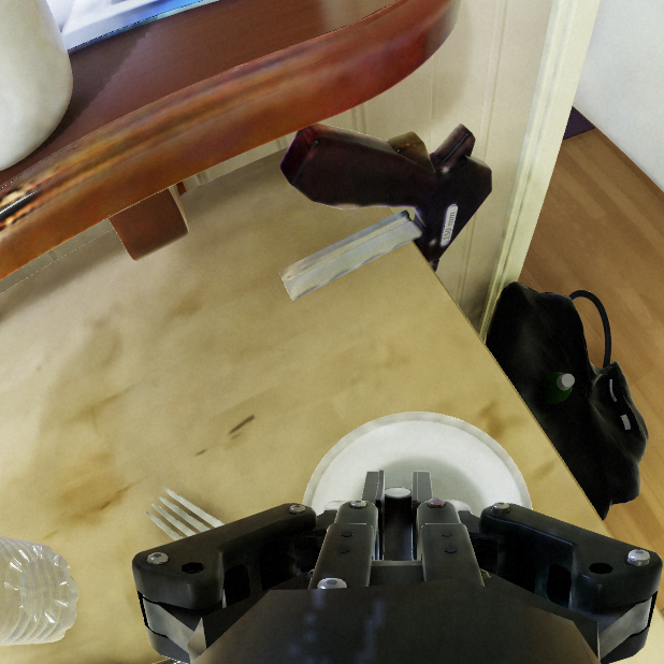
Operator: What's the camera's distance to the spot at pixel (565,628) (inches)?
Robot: 2.3 in.
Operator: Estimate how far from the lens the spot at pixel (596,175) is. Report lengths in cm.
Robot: 149.0 cm.
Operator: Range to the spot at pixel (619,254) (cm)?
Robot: 134.9 cm.
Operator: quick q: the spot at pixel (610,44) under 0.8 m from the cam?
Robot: No.
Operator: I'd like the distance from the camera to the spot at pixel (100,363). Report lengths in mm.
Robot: 334 mm.
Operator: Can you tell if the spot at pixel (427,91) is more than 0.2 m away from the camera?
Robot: Yes.
